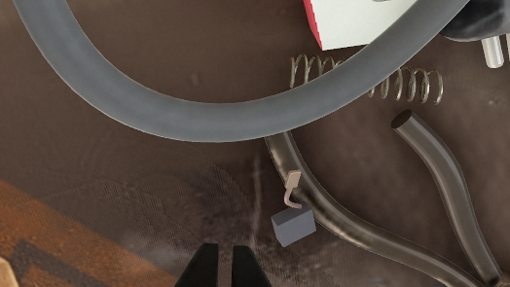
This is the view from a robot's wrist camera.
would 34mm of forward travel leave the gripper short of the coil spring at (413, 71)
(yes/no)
yes
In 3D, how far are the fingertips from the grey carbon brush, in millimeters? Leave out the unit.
82
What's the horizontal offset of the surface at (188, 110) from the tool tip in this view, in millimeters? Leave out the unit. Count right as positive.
-8
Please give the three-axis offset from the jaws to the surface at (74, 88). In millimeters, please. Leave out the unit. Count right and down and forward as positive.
-29, -30, 14
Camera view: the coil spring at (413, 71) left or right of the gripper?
right
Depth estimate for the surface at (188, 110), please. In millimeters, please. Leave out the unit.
124
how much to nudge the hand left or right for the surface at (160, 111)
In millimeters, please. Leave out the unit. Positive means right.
-14
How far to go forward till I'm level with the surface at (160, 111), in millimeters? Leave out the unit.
19
